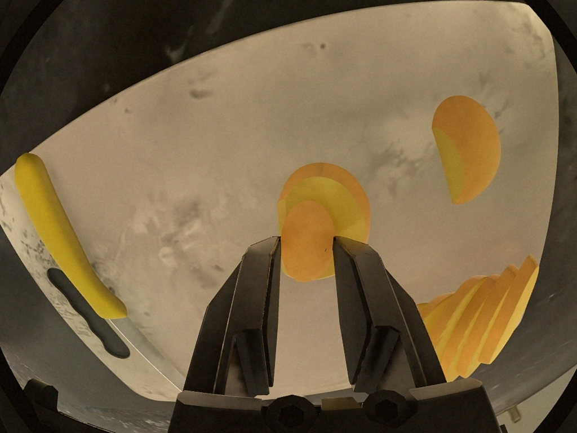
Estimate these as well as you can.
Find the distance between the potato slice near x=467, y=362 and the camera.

~114mm

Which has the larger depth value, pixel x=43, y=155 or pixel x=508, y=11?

Pixel x=43, y=155

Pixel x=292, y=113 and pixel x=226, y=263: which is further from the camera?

Pixel x=226, y=263

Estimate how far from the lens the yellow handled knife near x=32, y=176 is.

~91mm

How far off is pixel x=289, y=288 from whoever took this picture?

~130mm

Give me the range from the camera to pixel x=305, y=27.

~81mm

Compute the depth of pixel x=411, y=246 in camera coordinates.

~119mm

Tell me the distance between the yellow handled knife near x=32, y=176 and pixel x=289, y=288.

~128mm

